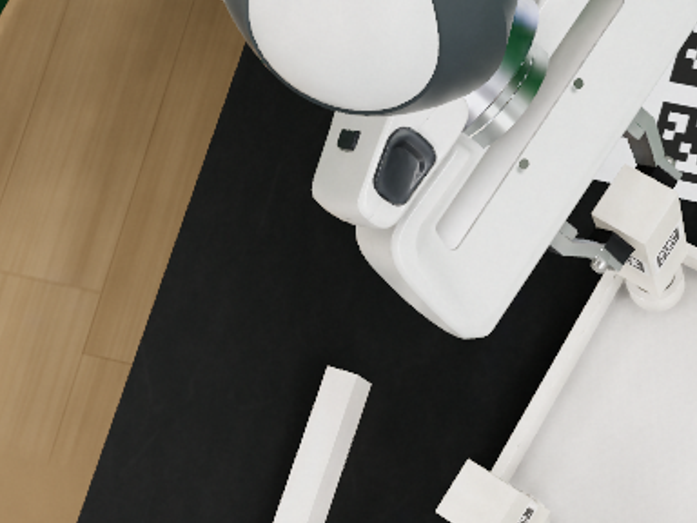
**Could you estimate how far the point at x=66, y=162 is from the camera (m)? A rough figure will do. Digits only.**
1.8

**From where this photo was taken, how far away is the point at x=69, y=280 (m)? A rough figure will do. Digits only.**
1.7

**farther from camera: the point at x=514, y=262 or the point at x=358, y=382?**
point at x=358, y=382

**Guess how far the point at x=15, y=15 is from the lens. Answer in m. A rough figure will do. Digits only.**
1.9

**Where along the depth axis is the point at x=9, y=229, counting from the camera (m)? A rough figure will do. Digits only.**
1.8

